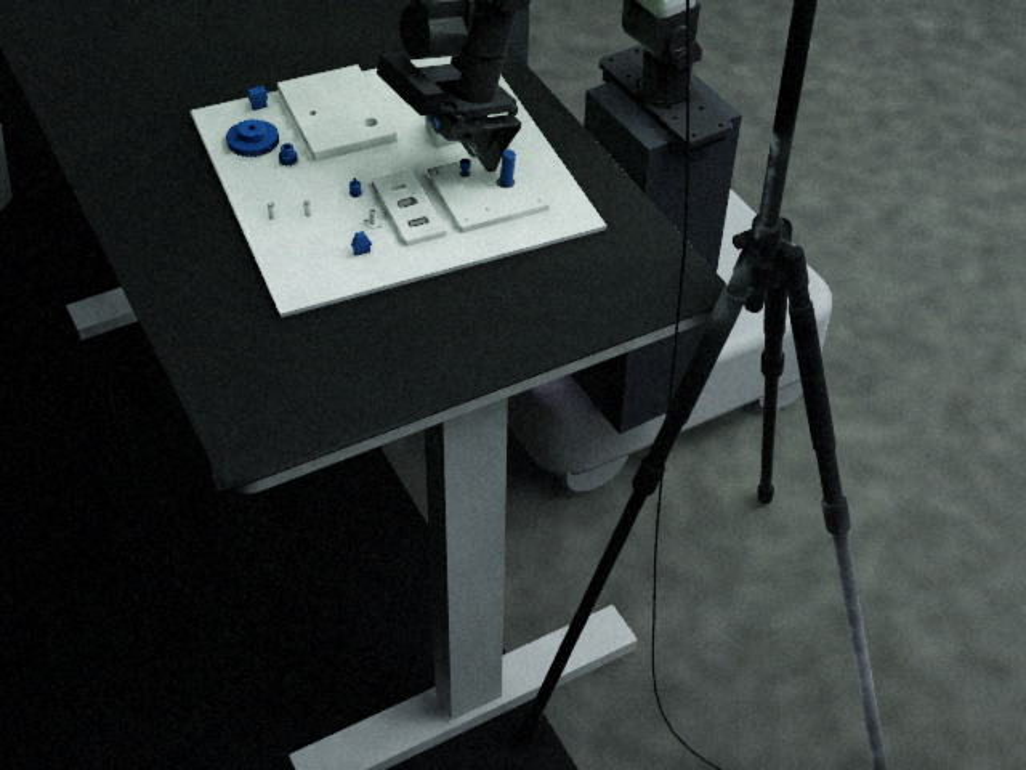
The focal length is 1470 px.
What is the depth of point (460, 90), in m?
1.606
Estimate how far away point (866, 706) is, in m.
1.864
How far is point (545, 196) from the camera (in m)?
1.703
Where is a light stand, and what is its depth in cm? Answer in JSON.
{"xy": [762, 244], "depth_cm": 151.0}
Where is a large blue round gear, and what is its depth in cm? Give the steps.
Location: (258, 132)
Edges: (226, 137), (278, 137)
Span in pixels = 278 - 226 = 52 px
Physical span ≈ 6.2 cm
Depth = focal length × physical span / span in pixels = 1470 × 6.2 / 52 = 175.3 cm
